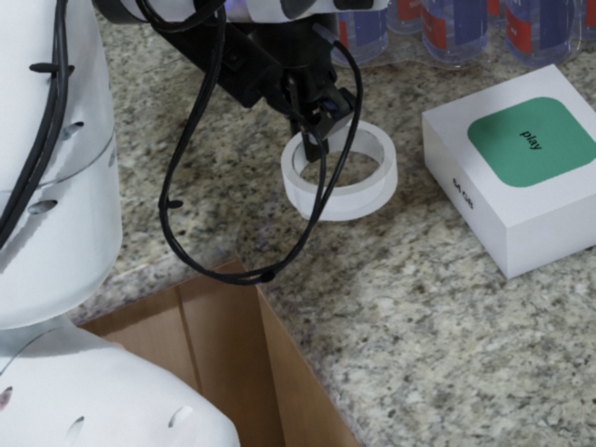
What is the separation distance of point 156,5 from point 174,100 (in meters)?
0.446

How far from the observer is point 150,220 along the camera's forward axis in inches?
58.92

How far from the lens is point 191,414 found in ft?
2.807

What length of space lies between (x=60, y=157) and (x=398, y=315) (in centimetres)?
66.2

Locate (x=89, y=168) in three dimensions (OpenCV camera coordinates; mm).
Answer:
(-101, -27, 782)

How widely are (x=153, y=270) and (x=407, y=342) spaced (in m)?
0.248

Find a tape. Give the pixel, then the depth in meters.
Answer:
[353,195], 1.362 meters

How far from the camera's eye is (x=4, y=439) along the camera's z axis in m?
0.863

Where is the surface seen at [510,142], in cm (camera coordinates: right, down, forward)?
(18.7, -7.1, 142.2)

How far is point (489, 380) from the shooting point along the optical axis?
4.355 ft

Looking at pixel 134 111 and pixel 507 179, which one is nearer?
pixel 507 179

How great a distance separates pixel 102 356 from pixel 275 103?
39.5cm

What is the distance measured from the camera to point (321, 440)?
1553 mm

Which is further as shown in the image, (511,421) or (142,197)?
(142,197)

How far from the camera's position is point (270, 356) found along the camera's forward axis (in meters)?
1.621

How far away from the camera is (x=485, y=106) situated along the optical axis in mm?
1458

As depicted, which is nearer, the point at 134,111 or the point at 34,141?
the point at 34,141

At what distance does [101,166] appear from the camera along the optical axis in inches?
31.19
